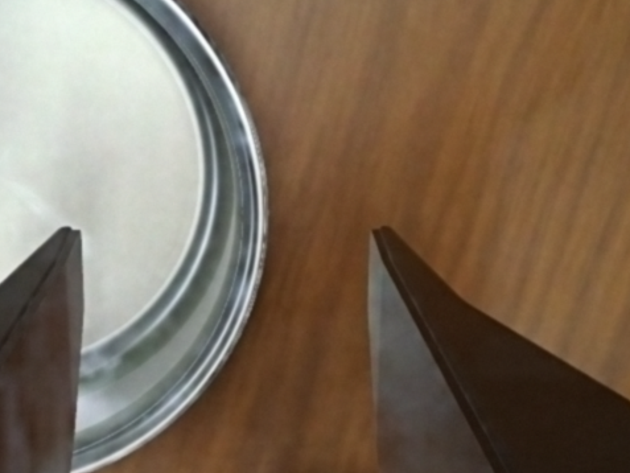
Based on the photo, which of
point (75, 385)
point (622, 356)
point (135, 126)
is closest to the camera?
point (75, 385)

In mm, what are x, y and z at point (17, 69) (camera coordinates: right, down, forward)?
(-51, -29, 203)

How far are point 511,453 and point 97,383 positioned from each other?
133 millimetres

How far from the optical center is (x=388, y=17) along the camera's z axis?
206 millimetres

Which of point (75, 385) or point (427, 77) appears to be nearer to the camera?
point (75, 385)

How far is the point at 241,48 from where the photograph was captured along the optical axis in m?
0.206

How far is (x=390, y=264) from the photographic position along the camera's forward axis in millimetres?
142

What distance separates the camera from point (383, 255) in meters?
0.145

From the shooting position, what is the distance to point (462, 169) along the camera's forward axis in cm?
21.5

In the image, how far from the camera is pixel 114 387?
0.697 ft

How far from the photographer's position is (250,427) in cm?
22.8

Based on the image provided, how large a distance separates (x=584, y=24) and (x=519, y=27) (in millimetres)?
11

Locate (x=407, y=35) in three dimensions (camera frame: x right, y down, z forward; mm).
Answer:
(16, -35, 207)

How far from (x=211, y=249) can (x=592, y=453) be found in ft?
0.405

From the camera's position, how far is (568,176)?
21.7cm

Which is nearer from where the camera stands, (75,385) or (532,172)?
(75,385)

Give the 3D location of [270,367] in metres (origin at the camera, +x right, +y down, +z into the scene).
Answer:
(-0.008, 0.025, 0.224)

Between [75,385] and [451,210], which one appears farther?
[451,210]

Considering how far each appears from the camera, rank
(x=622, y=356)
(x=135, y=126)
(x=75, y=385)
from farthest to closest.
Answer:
(x=622, y=356) → (x=135, y=126) → (x=75, y=385)

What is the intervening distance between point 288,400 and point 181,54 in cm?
6.9

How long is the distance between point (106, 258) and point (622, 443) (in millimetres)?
131

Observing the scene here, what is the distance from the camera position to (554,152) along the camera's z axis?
0.215 metres

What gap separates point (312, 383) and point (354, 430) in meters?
0.013
